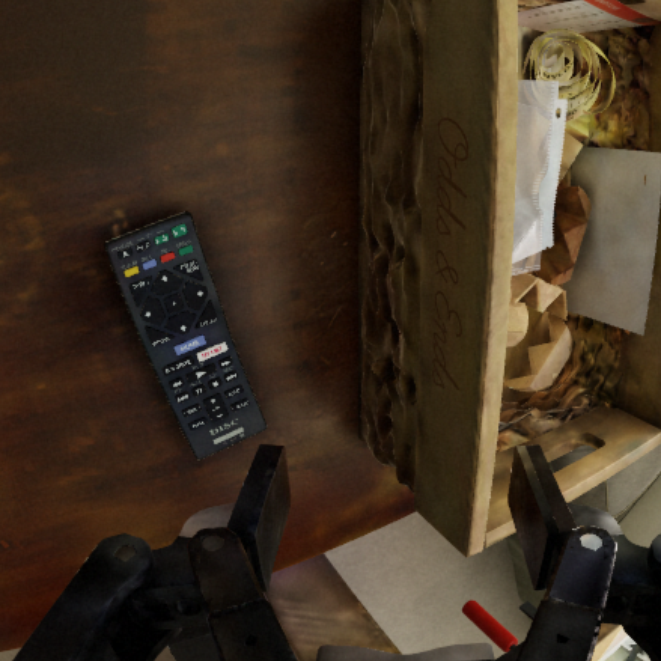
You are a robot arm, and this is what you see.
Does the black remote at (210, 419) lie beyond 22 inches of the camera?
No.
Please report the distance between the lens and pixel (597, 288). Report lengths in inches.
About 14 inches.
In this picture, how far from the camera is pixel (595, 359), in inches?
About 14 inches.
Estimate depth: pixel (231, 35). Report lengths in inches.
About 9 inches.
